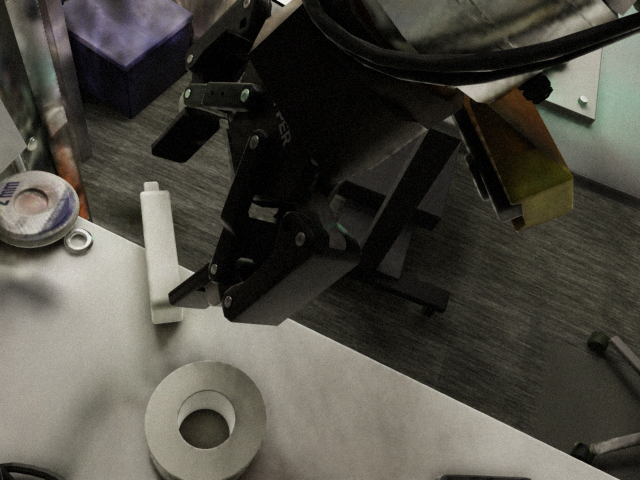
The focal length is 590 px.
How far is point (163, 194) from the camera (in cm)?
31.8
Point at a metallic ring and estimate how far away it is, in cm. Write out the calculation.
Position in the image: (67, 236)
Endpoints: (64, 241), (93, 241)
Size in the image = 93 - 64 = 29 px
Actual size ≈ 1.5 cm
Distance from the camera = focal length × actual size / size in the image = 590 × 1.5 / 29 = 30.5 cm
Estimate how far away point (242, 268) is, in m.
0.253
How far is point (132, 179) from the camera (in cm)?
192.5
